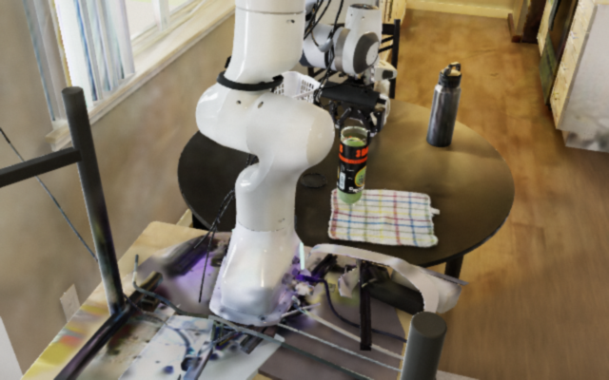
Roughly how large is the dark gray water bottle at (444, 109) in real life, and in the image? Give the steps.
Real span ~ 20.9 cm
Endpoints: (438, 147), (448, 88)
Span in pixels = sqrt((448 - 438)**2 + (147 - 88)**2) = 60 px
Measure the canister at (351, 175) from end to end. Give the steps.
Real span ~ 22.2 cm
Endpoints: (349, 207), (355, 126)
Span in pixels = sqrt((355 - 349)**2 + (207 - 126)**2) = 81 px
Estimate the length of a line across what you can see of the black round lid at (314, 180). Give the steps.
Real span ~ 8.1 cm
Endpoints: (300, 180), (327, 180)
Span in pixels = 327 - 300 = 27 px
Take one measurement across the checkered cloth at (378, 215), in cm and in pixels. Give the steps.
Real span ~ 27.8 cm
Endpoints: (332, 212), (431, 220)
Span in pixels = sqrt((431 - 332)**2 + (220 - 212)**2) = 99 px
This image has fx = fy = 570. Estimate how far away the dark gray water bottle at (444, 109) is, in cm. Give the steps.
Depth = focal length * real span / span in pixels = 570 * 20.9 / 60 = 198.6 cm
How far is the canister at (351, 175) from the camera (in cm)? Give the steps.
Depth = focal length * real span / span in pixels = 570 * 22.2 / 81 = 156.2 cm
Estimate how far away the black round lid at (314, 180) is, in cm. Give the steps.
Depth = focal length * real span / span in pixels = 570 * 8.1 / 27 = 171.0 cm
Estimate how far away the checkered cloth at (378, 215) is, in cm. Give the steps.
Depth = focal length * real span / span in pixels = 570 * 27.8 / 99 = 160.1 cm
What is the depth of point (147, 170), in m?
2.287
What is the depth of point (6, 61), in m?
1.450
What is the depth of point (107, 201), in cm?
202.9
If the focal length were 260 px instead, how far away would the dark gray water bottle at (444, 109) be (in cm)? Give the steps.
Depth = focal length * real span / span in pixels = 260 * 20.9 / 60 = 90.6 cm
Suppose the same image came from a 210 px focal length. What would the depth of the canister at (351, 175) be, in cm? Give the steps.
Depth = focal length * real span / span in pixels = 210 * 22.2 / 81 = 57.6 cm
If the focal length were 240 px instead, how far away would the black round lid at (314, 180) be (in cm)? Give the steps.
Depth = focal length * real span / span in pixels = 240 * 8.1 / 27 = 72.0 cm
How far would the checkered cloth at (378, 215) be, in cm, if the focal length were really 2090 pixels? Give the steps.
Depth = focal length * real span / span in pixels = 2090 * 27.8 / 99 = 586.9 cm
